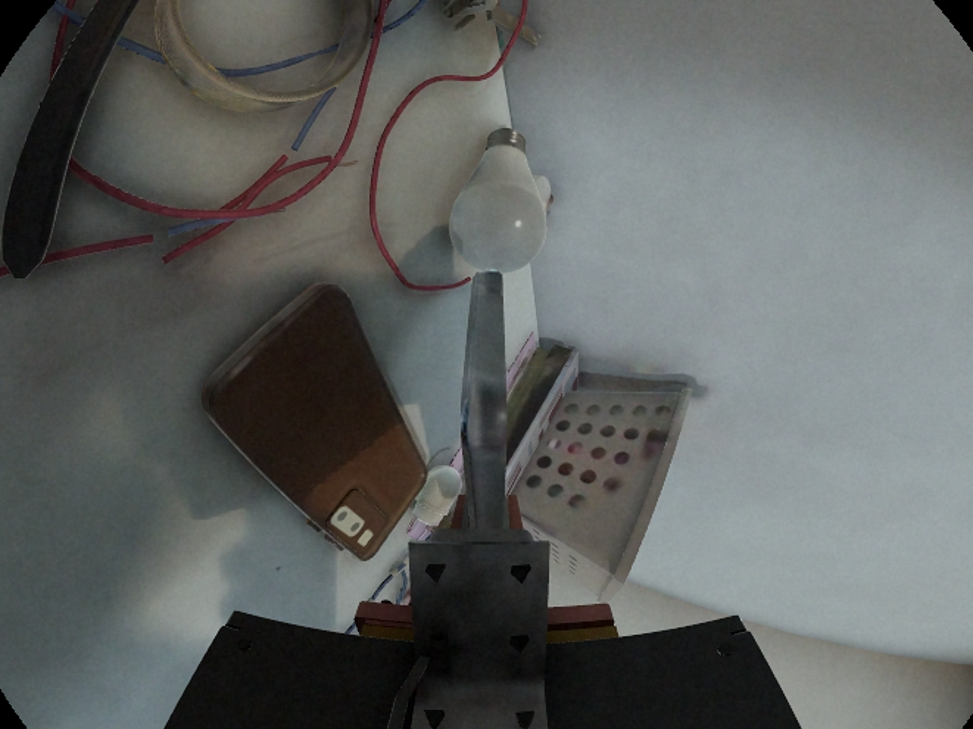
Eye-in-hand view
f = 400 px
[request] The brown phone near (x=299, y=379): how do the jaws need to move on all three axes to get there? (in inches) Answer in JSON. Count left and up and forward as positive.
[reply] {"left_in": 3, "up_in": 2, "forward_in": 0}
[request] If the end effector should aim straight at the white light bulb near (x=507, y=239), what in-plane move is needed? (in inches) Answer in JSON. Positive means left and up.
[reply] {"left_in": 0, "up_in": 5}
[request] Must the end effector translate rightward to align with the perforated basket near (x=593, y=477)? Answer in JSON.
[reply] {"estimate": true}
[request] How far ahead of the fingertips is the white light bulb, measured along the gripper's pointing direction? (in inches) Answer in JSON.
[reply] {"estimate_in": 3}
